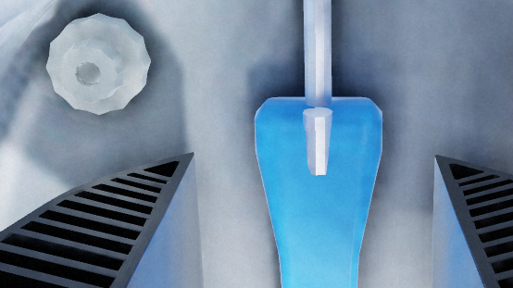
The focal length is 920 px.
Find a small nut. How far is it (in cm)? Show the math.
Pixel: (85, 81)
Opposite edges: (65, 99), (132, 27)
Size in pixels = √((132 - 65)² + (99 - 27)²) = 98 px
Real size ≈ 1.5 cm
Distance = focal length × real size / size in pixels = 920 × 1.5 / 98 = 14.1 cm
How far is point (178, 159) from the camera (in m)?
0.127
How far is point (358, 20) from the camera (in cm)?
14.0
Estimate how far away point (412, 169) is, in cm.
14.6
